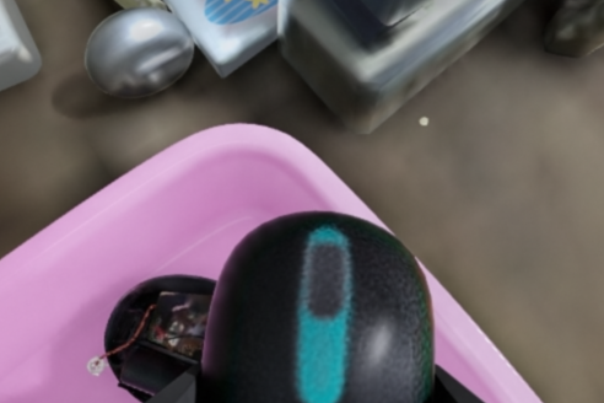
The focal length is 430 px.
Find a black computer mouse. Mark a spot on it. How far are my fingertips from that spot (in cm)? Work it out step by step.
Where the fingertips would meet: pixel (316, 381), depth ≈ 11.1 cm
Black computer mouse: pixel (285, 345), depth ≈ 8.4 cm
Forward = object depth - fingertip depth = 8.4 - 11.1 = -2.7 cm
Right of the fingertips ≈ -0.6 cm
Down from the fingertips ≈ -1.7 cm
Straight-line distance = √(forward² + right² + down²) = √((-2.7)² + (-0.6)² + (-1.7)²) = 3.2 cm
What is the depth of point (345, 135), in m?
0.21
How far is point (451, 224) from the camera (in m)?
0.20
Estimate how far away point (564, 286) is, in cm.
19.4
